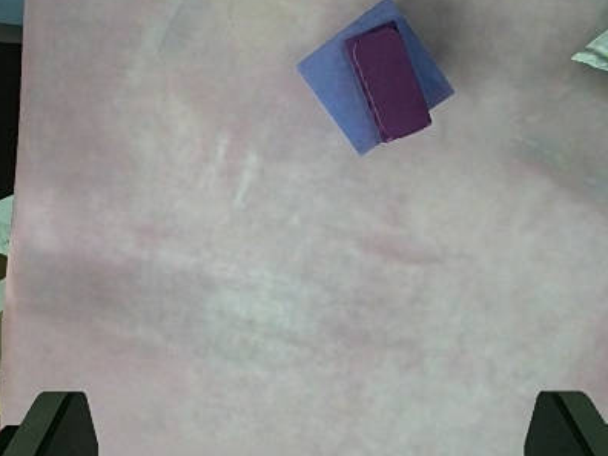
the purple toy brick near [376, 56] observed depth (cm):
25.4
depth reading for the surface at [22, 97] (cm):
38.1
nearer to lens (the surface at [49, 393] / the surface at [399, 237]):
surface at [49, 393]
